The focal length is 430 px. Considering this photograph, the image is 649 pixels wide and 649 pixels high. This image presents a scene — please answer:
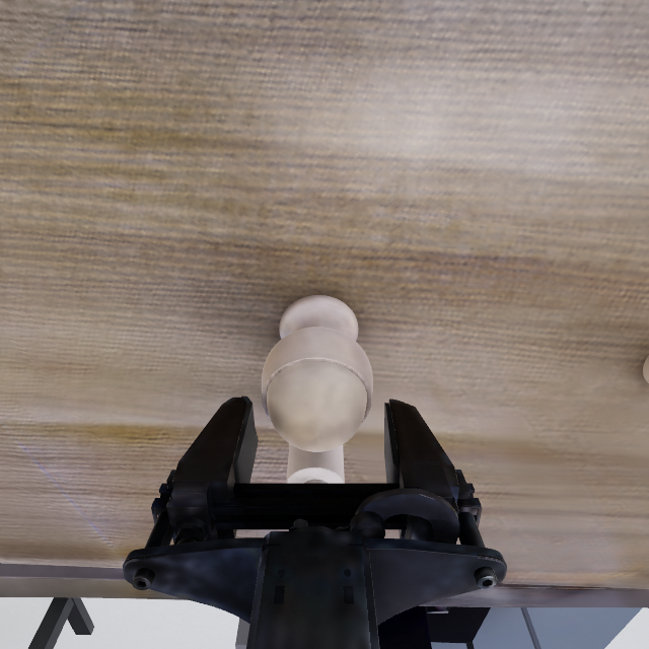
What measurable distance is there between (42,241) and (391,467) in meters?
0.191

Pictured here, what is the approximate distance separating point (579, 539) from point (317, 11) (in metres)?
0.390

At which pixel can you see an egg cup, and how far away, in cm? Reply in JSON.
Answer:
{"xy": [333, 327], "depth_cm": 21.6}

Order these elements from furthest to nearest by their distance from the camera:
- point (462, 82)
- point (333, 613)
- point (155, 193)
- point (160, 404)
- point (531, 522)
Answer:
point (531, 522) → point (160, 404) → point (155, 193) → point (462, 82) → point (333, 613)

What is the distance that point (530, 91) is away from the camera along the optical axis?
17.0 centimetres

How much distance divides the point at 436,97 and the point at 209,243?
0.118 metres

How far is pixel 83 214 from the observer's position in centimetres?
19.7

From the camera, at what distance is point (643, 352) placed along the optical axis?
238mm

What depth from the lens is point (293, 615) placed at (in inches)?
3.71

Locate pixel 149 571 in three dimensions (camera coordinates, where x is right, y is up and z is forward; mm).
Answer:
(-46, -66, 114)

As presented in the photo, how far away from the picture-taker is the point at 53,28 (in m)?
0.160

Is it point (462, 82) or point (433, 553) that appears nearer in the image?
point (433, 553)

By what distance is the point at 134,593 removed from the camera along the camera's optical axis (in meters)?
0.364

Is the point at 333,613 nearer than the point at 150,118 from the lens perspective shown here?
Yes

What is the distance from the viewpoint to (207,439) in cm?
14.4

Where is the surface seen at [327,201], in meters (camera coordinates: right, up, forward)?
(0.001, 0.056, 0.193)

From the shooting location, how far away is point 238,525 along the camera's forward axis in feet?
0.434
